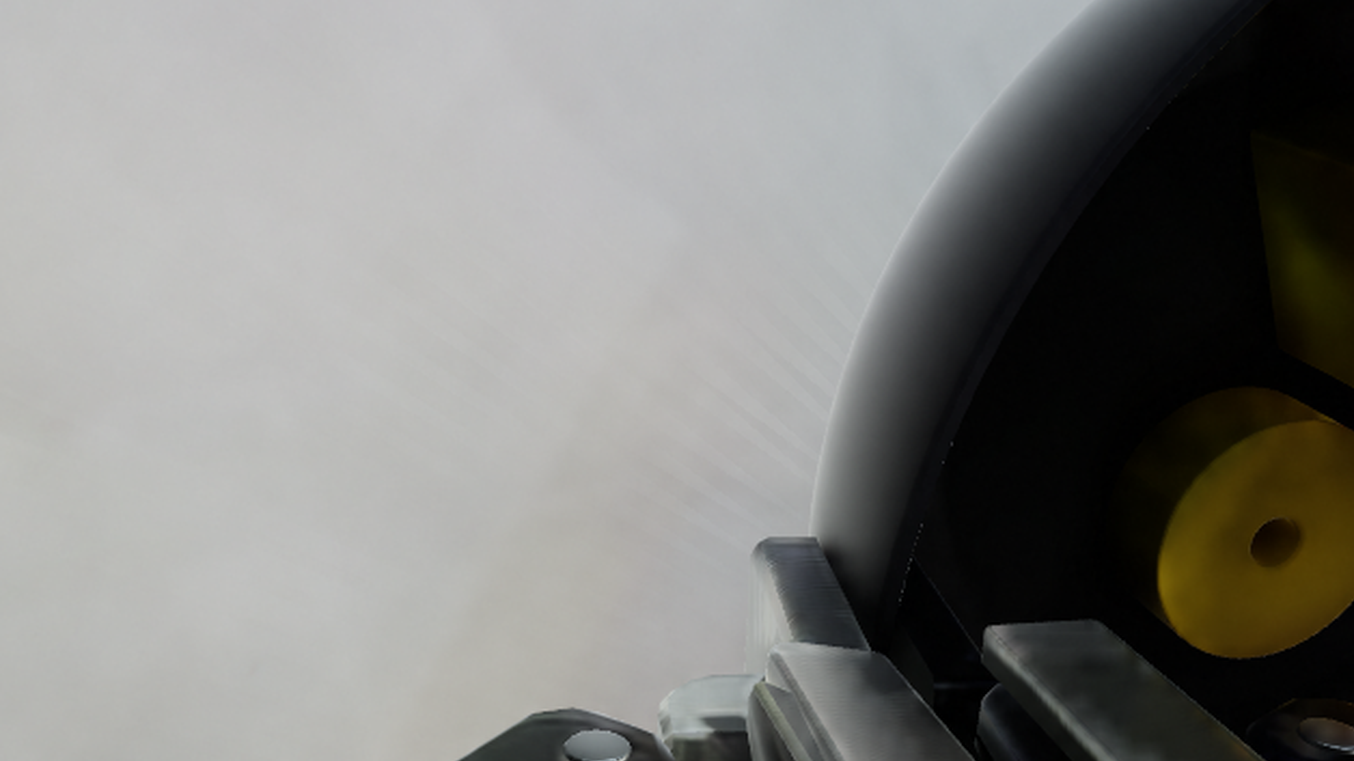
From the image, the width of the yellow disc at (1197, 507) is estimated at 3.7 centimetres.
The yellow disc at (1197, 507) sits 21.3 centimetres from the camera.
